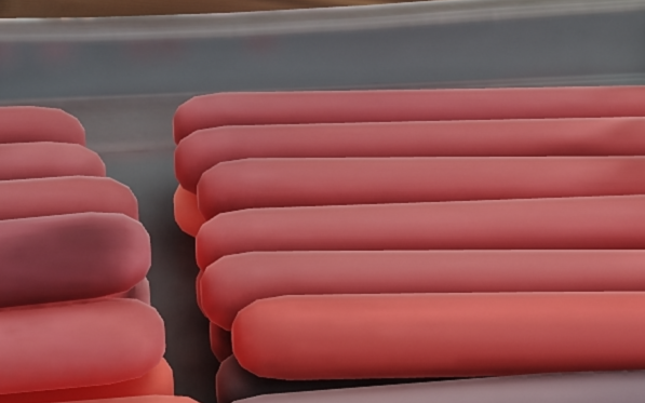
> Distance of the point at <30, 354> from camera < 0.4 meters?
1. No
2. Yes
2.
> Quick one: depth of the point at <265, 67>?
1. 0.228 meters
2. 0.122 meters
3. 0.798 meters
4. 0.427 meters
4.
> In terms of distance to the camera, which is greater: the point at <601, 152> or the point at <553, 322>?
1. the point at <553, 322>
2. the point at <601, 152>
2.
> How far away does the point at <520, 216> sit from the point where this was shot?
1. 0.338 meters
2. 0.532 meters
1.
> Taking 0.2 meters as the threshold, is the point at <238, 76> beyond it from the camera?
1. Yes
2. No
1.
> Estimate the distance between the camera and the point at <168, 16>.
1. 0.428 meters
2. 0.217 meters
1.
